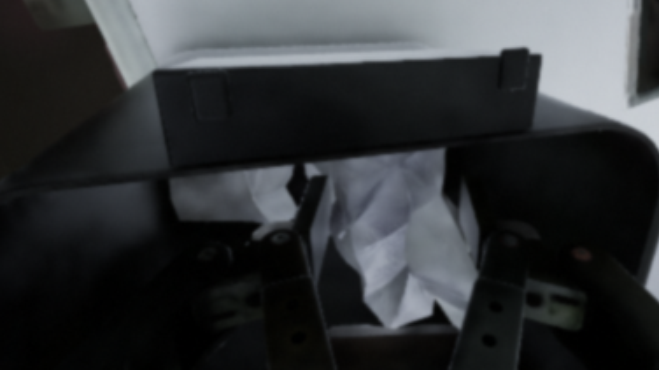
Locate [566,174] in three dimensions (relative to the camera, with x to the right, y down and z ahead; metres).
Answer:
(0.095, -0.005, 0.152)

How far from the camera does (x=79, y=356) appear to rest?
10.2cm

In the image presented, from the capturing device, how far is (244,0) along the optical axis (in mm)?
225

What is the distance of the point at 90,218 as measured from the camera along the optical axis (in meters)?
0.17

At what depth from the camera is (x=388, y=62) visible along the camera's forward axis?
3.35 inches

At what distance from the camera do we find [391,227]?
14.1 cm

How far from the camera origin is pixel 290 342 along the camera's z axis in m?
0.09

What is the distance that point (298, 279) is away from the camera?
0.11 m

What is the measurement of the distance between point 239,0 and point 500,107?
17.8cm

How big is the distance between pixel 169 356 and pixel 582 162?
14.1cm

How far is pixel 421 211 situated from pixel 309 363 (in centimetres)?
6.1

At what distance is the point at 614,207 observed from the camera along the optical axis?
5.20 inches

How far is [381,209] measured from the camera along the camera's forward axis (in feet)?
0.47

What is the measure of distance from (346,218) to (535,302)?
0.06 m

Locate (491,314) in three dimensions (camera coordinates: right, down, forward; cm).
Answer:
(3.6, 2.7, 9.1)

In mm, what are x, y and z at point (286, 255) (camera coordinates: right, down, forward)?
(-9, 17, 122)
